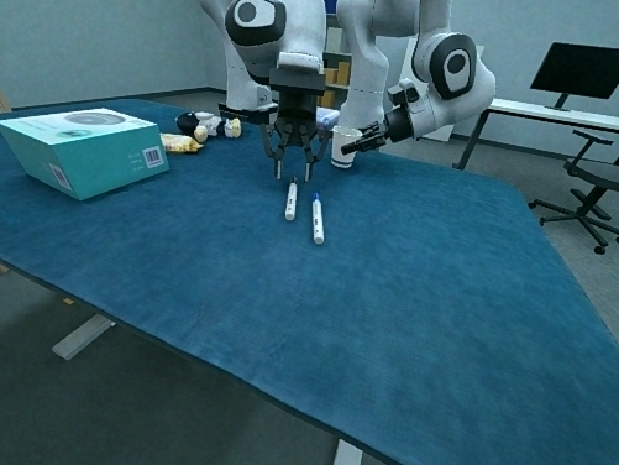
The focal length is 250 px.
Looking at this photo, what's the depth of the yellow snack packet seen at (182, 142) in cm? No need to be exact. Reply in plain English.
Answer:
Maybe 61 cm.
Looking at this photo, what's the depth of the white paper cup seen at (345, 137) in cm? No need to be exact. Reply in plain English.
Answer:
Maybe 58 cm.
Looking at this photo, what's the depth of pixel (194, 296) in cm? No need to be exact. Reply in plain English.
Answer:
Maybe 30 cm.
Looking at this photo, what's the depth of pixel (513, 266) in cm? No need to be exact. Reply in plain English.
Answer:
Maybe 37 cm.
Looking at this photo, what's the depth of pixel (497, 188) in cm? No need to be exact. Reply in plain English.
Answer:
Maybe 61 cm.
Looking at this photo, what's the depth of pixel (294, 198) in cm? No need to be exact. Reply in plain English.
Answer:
Maybe 46 cm.
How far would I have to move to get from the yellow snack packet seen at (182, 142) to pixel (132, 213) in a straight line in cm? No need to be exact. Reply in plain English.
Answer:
It's about 27 cm.
